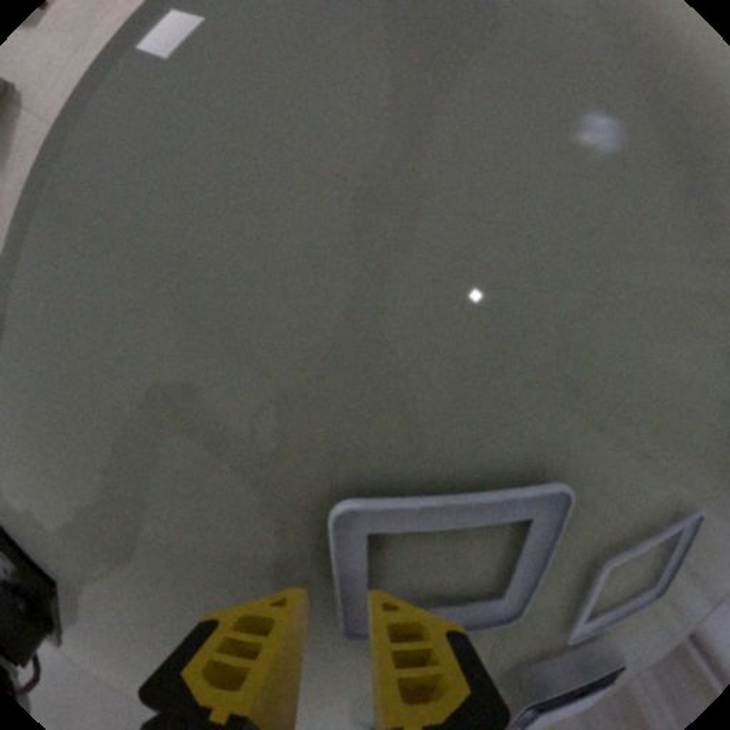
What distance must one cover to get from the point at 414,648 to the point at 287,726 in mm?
50

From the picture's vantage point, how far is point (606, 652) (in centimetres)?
13.2

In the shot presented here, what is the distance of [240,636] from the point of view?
64mm

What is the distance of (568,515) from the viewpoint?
9.8 cm

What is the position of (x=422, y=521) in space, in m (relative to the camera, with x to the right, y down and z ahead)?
(0.020, 0.053, 0.104)

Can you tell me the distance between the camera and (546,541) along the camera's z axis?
0.107 m

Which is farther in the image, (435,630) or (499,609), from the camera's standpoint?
(499,609)

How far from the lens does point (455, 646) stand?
0.204ft

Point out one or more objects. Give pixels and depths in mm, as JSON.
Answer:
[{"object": "white switch", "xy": [548, 693], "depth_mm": 120}]

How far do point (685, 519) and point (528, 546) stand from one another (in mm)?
115

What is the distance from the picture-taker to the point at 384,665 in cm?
5.7

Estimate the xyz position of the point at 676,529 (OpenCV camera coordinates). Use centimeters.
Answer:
(16.9, 8.9, 10.8)

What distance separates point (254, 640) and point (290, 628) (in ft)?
0.044

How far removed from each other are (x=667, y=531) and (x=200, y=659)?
0.213 m

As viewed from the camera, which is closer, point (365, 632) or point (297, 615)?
point (297, 615)

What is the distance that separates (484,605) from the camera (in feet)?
0.389

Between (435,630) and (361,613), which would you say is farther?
(361,613)

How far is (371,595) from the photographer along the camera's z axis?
0.302 feet
